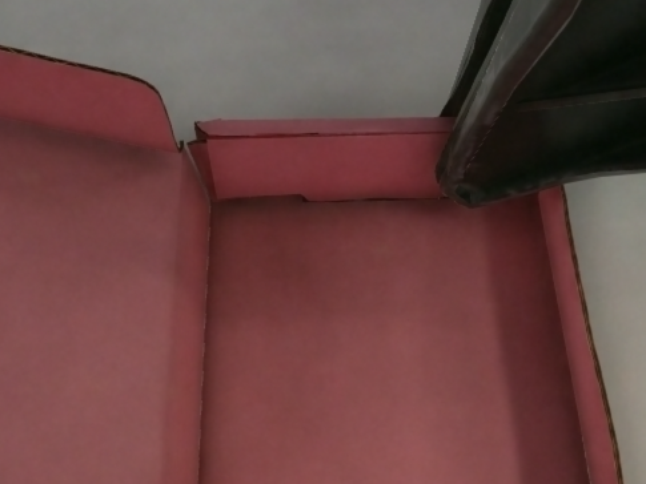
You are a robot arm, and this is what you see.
### Quick one: depth of the spot at (616, 275)?
21.0 cm

### Give me the depth of the spot at (357, 483).
18.4 cm

### the depth at the spot at (466, 407)?
19.2 cm

### Given 9.2 cm, is the spot at (342, 342) nearer the camera than that?
no

### What's the length of the vector from the spot at (305, 214) to the spot at (466, 407)?
5.8 cm

### How far away from the viewer does the spot at (548, 407) sit?
19.2 cm

### Let me know the depth of the spot at (53, 194).
18.2 cm

### What's the z-distance of the spot at (305, 214) from the camera?
21.6 cm

